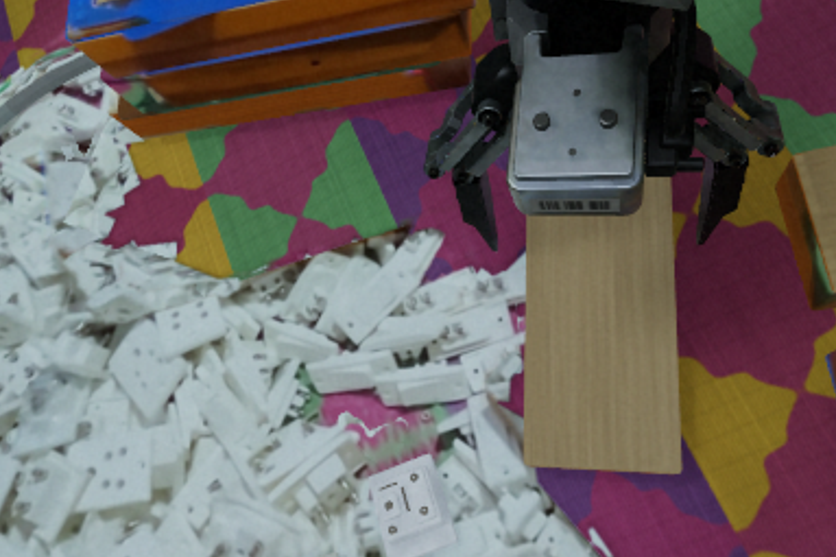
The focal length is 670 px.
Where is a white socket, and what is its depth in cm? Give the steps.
Pixel: (407, 514)
Edges: (395, 465), (425, 554)
Apparent size = sqrt((425 - 395)^2 + (554 - 465)^2) = 94 px
Real size ≈ 5.4 cm
Distance = focal length * real size / apparent size = 670 * 5.4 / 94 = 38.5 cm
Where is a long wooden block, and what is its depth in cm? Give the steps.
Pixel: (570, 394)
Edges: (526, 324), (676, 324)
Apparent size = 676 - 526 = 150 px
Real size ≈ 7.7 cm
Distance = focal length * real size / apparent size = 670 * 7.7 / 150 = 34.4 cm
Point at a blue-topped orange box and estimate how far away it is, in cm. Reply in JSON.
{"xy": [260, 70], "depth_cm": 42.7}
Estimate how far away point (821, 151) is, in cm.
34.5
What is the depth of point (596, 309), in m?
0.359
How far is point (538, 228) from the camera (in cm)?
37.8
